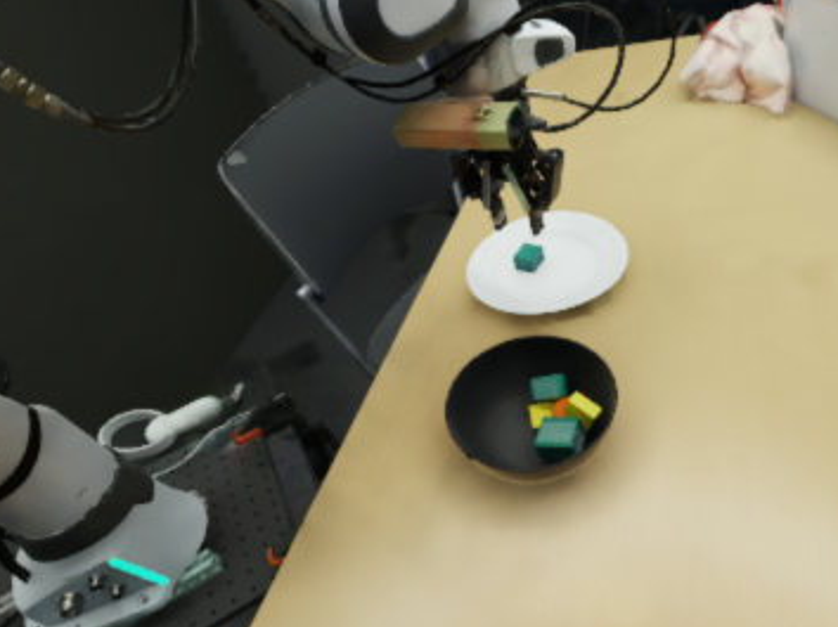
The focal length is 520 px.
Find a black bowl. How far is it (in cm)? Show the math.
Pixel: (486, 422)
Edges: (445, 409), (615, 409)
Span in pixels = 615 - 445 = 170 px
True span ≈ 17.3 cm
Depth = focal length · true span / span in pixels = 520 · 17.3 / 170 = 52.9 cm
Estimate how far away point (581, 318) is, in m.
0.67
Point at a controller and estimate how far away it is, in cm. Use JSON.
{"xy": [202, 408], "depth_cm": 82.3}
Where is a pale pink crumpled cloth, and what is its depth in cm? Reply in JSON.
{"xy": [749, 43], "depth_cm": 89.5}
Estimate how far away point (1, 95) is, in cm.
155.1
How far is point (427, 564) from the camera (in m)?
0.50
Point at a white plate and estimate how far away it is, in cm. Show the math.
Pixel: (569, 259)
Edges: (466, 280), (627, 246)
Span in pixels = √((627 - 466)² + (280 - 246)²) = 165 px
True span ≈ 22.6 cm
Depth = focal length · true span / span in pixels = 520 · 22.6 / 165 = 71.2 cm
